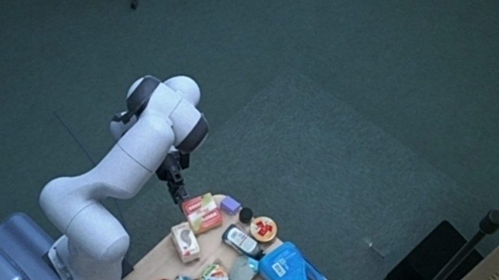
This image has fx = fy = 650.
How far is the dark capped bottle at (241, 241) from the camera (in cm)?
188.3
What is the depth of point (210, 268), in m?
1.84
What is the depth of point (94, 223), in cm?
147.2
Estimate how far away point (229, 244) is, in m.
1.90
